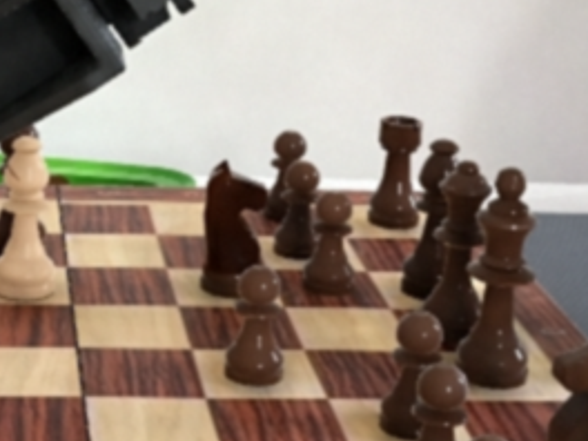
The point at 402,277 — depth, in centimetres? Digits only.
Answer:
48.9
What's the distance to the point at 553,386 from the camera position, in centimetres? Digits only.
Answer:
43.1
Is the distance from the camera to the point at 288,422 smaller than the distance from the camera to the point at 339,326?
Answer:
yes
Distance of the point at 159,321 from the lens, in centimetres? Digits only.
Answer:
44.9
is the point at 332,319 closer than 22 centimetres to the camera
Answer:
no
